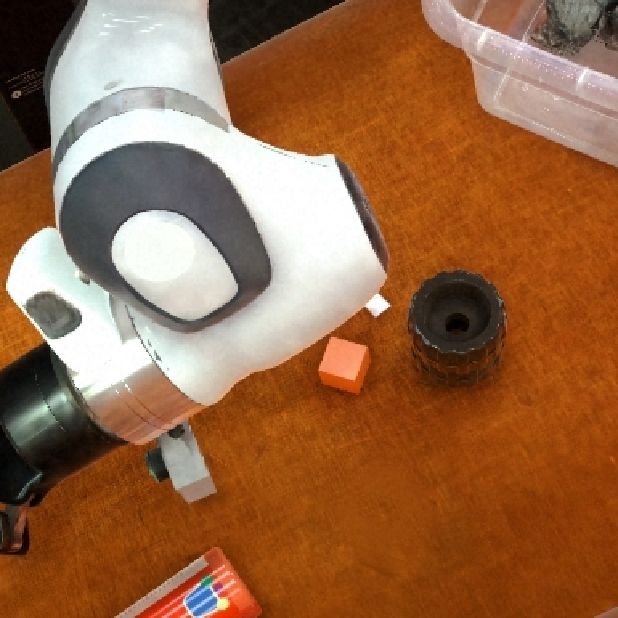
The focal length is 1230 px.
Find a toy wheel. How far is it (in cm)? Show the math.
Location: (430, 339)
Edges: (457, 269), (457, 374)
Apparent size = 374 - 269 = 105 px
True size: about 6.5 cm
Distance from the camera = focal length * true size / apparent size = 1230 * 6.5 / 105 = 76.1 cm
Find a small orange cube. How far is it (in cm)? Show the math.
Location: (336, 361)
Edges: (337, 388), (351, 342)
Apparent size = sqrt((351 - 337)^2 + (388 - 342)^2) = 48 px
True size: about 3.3 cm
Distance from the camera = focal length * true size / apparent size = 1230 * 3.3 / 48 = 84.6 cm
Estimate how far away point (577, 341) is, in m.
0.795
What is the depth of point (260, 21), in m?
1.531
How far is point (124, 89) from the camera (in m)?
0.599
